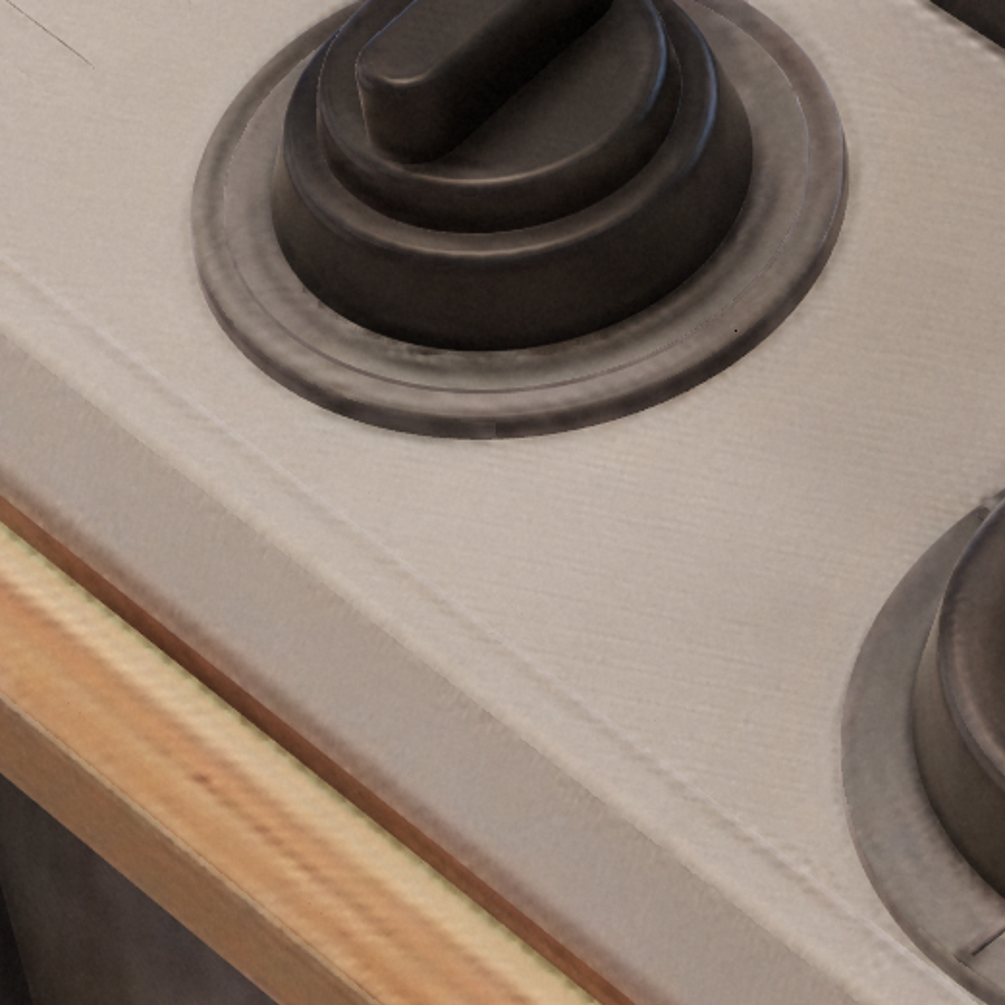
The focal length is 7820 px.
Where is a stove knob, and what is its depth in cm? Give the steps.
Position in the image: (546, 162)
Endpoints: (274, 175), (752, 175)
Size in the image = 752 - 274 = 478 px
Physical size: about 3.5 cm
Distance = focal length * physical size / size in the image = 7820 * 3.5 / 478 = 57.3 cm
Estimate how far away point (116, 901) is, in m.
0.688
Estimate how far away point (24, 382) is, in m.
0.584
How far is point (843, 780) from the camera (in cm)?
54.2
